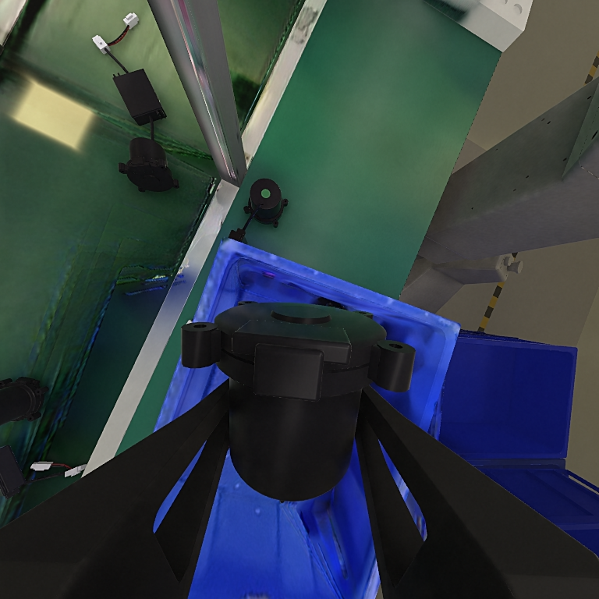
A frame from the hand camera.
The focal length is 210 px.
Prompt: How far does the camera sit from the black cylindrical component at (x=278, y=398)? Reply in plain English.
Response: The range from the camera to the black cylindrical component at (x=278, y=398) is 67 mm.

Prompt: Find the distance between the surface at (x=512, y=575) and the camera. Reply in plain English.
Response: The depth at the surface at (x=512, y=575) is 31 mm.

Prompt: So how far away from us is the surface at (x=443, y=370) in this picture? Reply in plain English.
Response: In camera coordinates, the surface at (x=443, y=370) has a depth of 312 mm.

Prompt: I'm wondering how far the black cylindrical component at (x=278, y=398) is from the surface at (x=434, y=234). Reply in plain English.
Response: The 3D distance between the surface at (x=434, y=234) and the black cylindrical component at (x=278, y=398) comes to 611 mm.

Prompt: Judging from the image, how far is the surface at (x=496, y=501) from the surface at (x=512, y=575)? Reply in plain English.
Response: The real-world distance between the surface at (x=496, y=501) and the surface at (x=512, y=575) is approximately 14 mm.

